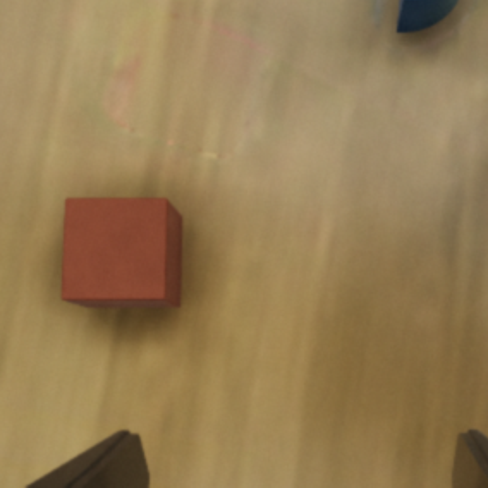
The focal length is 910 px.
(1) So if I just push forward from here, do I pass within 3.7 centimeters of the small red cube at (107, 255)? (Y/N)
Solution: N.
(2) Which one's closer to the fingers, the spot at pixel (103, 327) or the spot at pixel (85, 88)?
Solution: Pretty sure it's the spot at pixel (103, 327).
(3) Find the distance between the small red cube at (107, 255) and the camera.
Solution: Looks like 22.6 centimeters.
